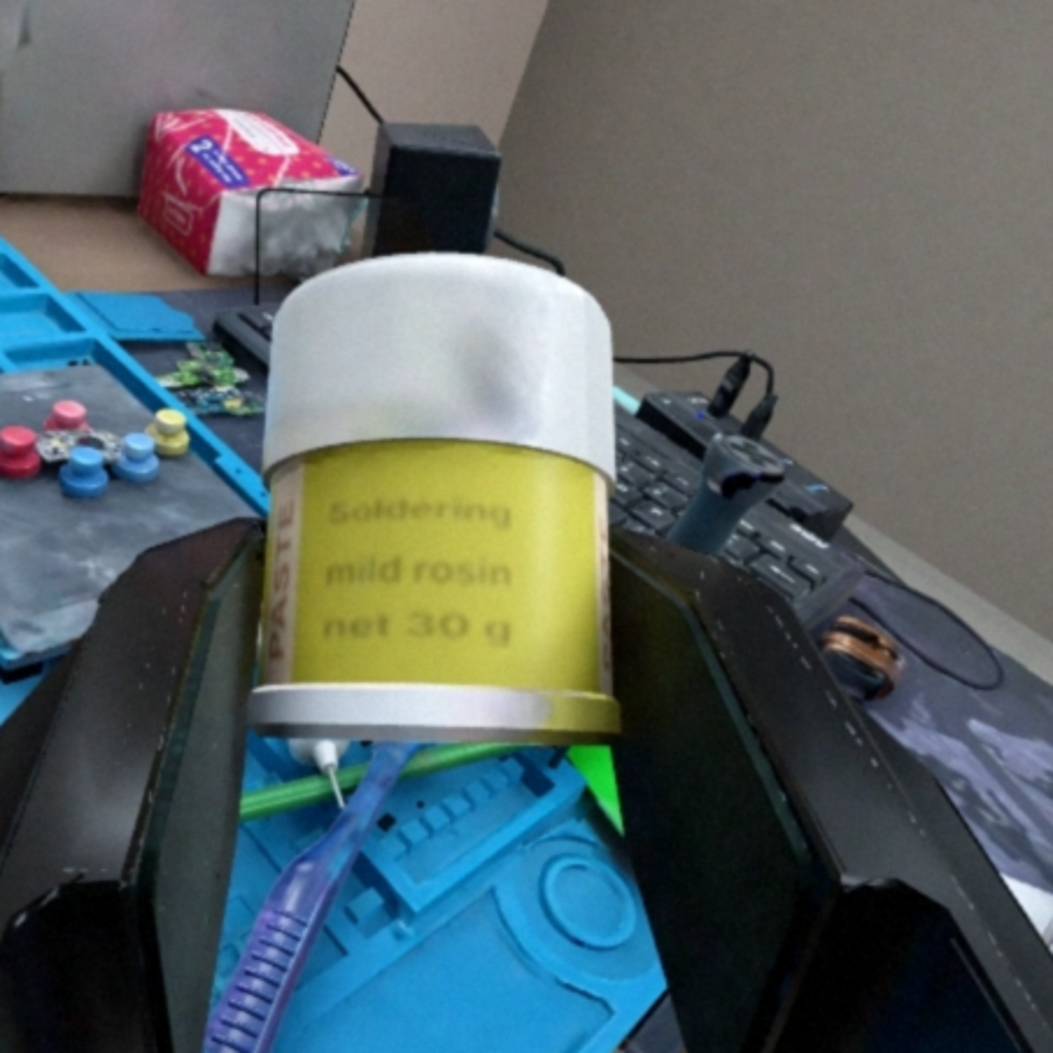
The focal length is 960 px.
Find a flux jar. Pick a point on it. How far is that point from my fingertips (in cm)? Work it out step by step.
Where the fingertips would meet: pixel (425, 539), depth ≈ 10.3 cm
Flux jar: pixel (359, 562), depth ≈ 7.7 cm
Ahead = object depth − fingertip depth = 7.7 − 10.3 = -2.6 cm
Right of the fingertips ≈ -0.5 cm
Down from the fingertips ≈ 0.0 cm
Straight-line distance = √(ahead² + right² + down²) = √((-2.6)² + (-0.5)² + 0.0²) = 2.6 cm
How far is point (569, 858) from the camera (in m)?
0.24
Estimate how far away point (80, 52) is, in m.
0.47
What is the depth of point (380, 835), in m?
0.23
